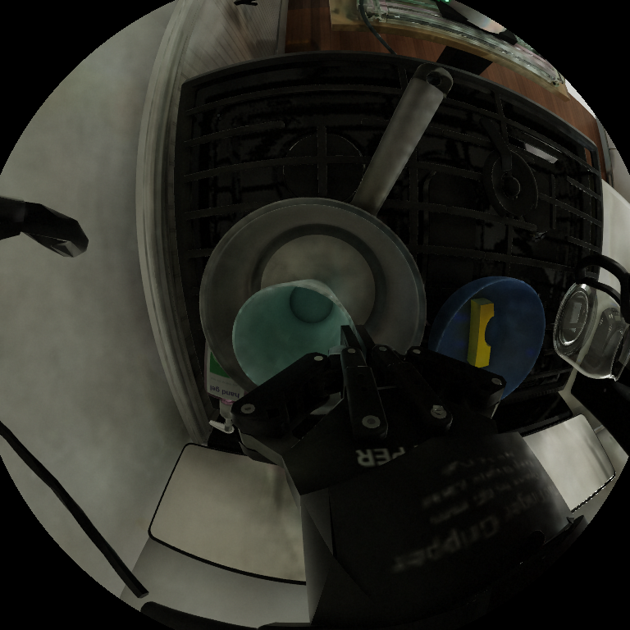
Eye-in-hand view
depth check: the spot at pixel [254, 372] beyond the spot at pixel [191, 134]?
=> no
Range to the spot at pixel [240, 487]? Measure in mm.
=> 240 millimeters
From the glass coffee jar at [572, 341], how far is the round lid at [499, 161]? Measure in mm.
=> 286 millimeters
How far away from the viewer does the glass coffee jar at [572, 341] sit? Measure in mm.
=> 206 millimeters
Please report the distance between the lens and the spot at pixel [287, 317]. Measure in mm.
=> 266 millimeters
